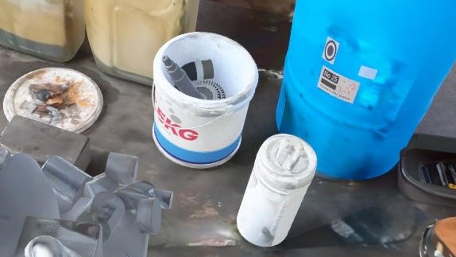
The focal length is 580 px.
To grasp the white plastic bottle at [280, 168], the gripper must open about 94 millimeters.
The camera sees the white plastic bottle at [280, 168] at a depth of 902 millimeters.
